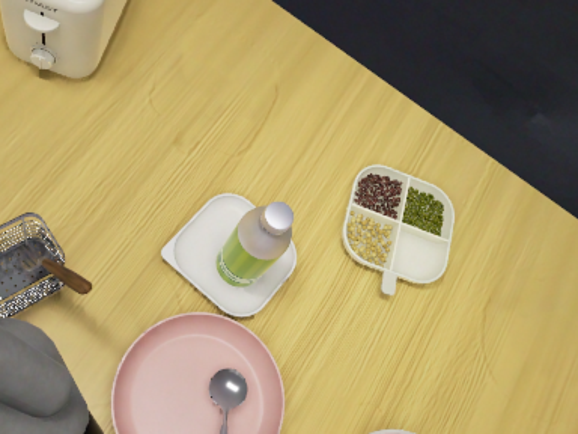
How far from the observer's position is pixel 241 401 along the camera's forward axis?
784 millimetres

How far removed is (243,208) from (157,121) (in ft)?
0.548

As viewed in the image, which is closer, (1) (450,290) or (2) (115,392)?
(2) (115,392)

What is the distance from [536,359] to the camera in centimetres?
94.4

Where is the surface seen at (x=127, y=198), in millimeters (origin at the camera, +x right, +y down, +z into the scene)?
(-207, -24, 844)

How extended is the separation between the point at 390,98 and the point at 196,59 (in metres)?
0.302

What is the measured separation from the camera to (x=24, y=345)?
13.56 inches

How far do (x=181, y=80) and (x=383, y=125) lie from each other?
12.06 inches

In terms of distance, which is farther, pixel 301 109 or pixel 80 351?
pixel 301 109

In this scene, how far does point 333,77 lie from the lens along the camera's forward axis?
100.9 cm

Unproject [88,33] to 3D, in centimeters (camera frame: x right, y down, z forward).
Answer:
(-24.0, -21.9, 78.7)

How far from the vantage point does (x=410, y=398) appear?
2.843ft

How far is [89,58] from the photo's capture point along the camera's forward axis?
83.9cm

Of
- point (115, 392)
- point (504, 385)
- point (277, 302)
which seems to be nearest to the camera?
point (115, 392)

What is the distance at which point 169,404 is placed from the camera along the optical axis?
0.768 meters

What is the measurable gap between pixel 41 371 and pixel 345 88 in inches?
29.45

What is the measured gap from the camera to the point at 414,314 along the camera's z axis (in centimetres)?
91.1
